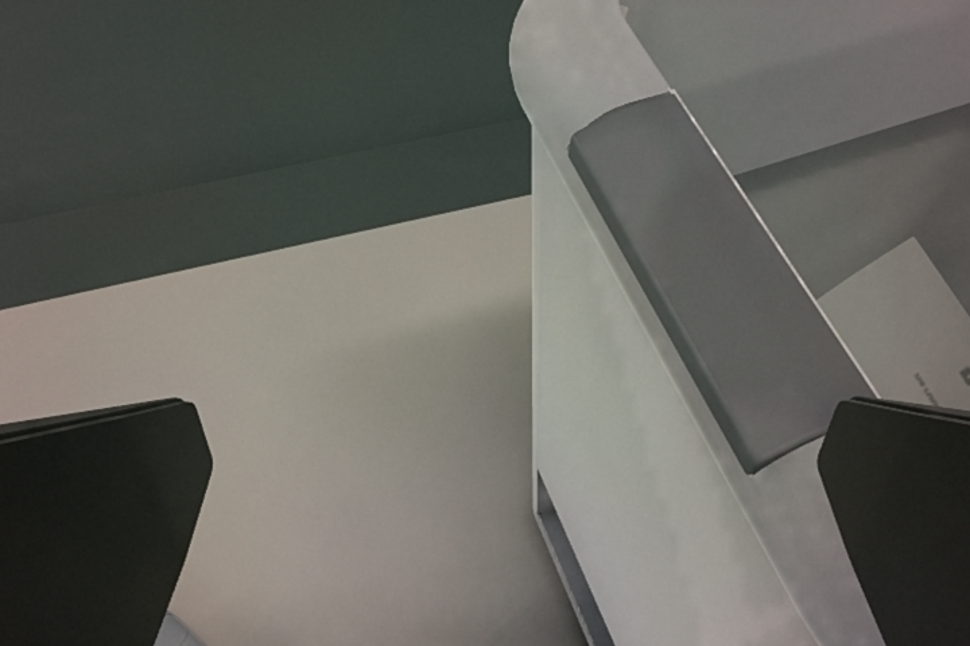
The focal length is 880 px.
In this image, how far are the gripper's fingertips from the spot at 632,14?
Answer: 14 cm
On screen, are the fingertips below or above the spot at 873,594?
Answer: above
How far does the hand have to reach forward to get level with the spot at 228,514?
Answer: 22 cm
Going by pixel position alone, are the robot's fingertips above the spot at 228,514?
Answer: yes
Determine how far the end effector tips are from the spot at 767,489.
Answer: 6 cm
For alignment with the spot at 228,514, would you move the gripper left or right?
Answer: left
